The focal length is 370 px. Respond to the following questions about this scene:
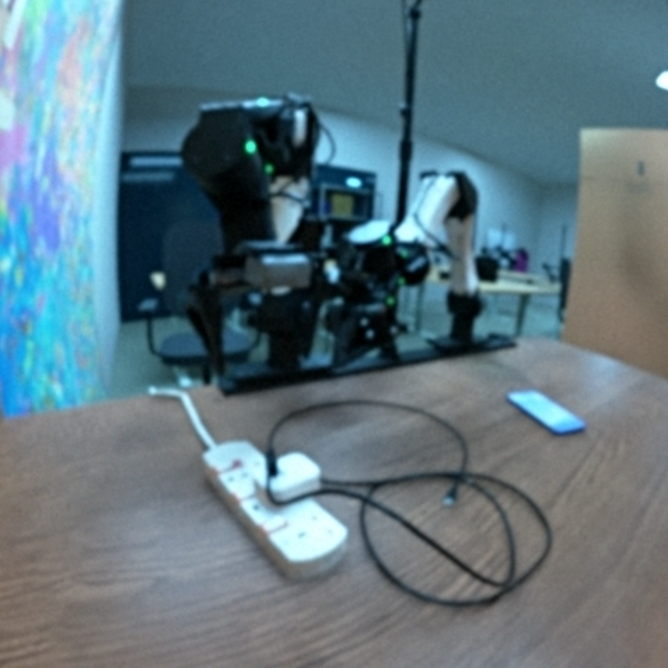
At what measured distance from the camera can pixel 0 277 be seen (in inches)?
22.43

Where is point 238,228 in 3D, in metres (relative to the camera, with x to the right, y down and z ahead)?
(-0.088, -0.097, 0.329)

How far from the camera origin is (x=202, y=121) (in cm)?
26.1

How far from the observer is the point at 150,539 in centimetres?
29.1

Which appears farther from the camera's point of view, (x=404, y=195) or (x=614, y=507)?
(x=404, y=195)

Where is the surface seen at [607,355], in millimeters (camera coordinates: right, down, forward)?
(894, 52, 997)

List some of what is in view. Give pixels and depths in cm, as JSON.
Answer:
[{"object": "phone", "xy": [538, 408], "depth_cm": 59.6}, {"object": "black charging cable", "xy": [268, 486], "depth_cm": 28.5}, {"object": "white power strip", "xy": [286, 537], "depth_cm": 28.1}]

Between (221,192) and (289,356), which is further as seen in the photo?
(289,356)

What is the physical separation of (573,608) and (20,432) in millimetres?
748

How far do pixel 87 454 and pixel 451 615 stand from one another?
0.472 m

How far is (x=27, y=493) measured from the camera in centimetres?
31.3

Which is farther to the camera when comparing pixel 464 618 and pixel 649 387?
pixel 649 387

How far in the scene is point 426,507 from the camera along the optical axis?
363 millimetres

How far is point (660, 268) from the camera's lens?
809mm

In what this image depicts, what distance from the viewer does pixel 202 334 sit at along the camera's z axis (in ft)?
1.090

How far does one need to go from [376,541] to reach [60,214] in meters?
1.510

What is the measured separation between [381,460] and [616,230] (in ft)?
3.572

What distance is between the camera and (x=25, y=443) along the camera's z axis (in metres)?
0.410
